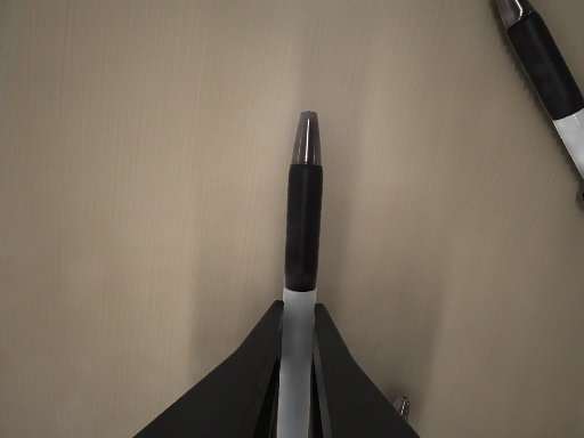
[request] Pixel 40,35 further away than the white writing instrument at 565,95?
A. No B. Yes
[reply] B.
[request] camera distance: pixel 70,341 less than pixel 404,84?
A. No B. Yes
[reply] A.
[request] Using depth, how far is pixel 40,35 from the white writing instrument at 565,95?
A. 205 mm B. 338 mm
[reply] A.
